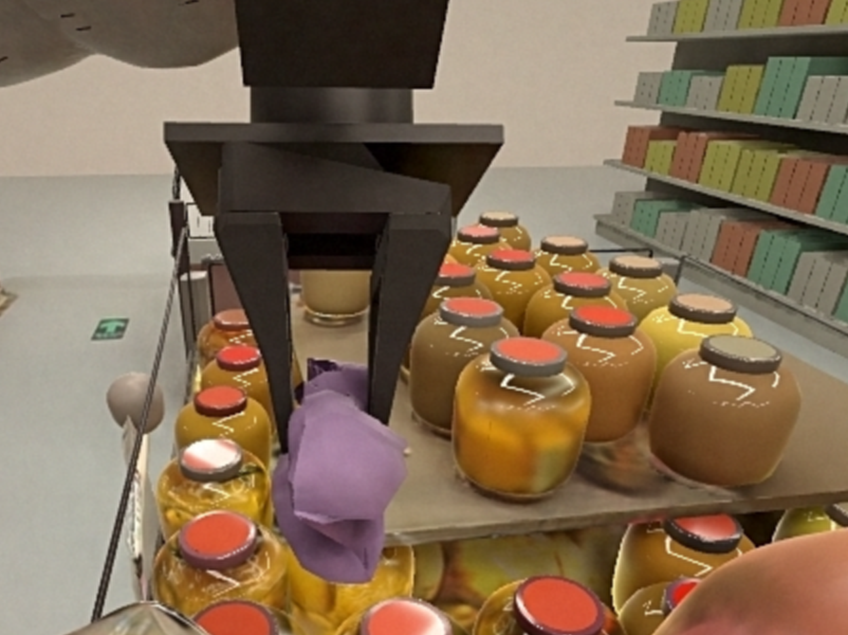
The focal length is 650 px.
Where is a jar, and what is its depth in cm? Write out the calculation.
Location: (740, 431)
Endpoints: (700, 483), (748, 337)
Size in pixels = √((748 − 700)² + (483 − 337)²) = 154 px
Physical size ≈ 14.9 cm
Distance from the camera = focal length × physical size ÷ size in pixels = 650 × 14.9 ÷ 154 = 62.9 cm
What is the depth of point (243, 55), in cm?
13.7
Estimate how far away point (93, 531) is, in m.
1.884
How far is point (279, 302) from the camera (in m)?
0.196
